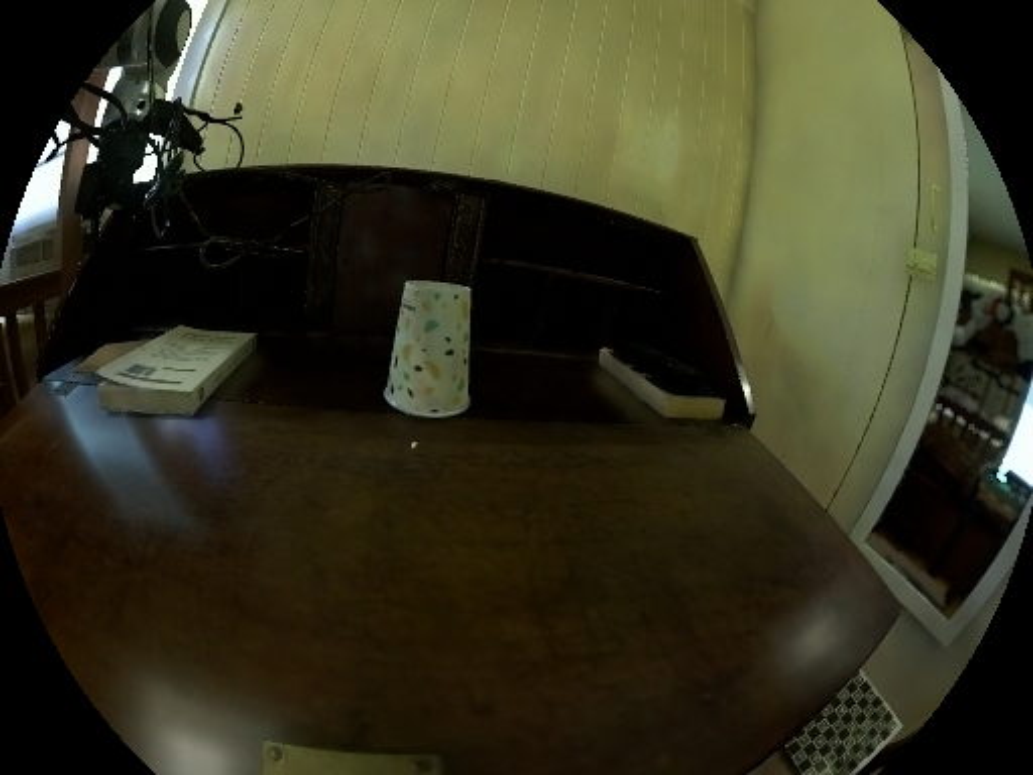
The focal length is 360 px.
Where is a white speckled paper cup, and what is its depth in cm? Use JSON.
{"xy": [416, 362], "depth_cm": 30.3}
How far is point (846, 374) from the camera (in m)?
0.591
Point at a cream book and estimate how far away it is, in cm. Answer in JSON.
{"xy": [198, 372], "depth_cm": 25.7}
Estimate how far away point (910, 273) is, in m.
0.404
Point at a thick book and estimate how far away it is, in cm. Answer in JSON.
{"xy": [652, 390], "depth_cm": 43.2}
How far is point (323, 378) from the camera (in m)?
0.353
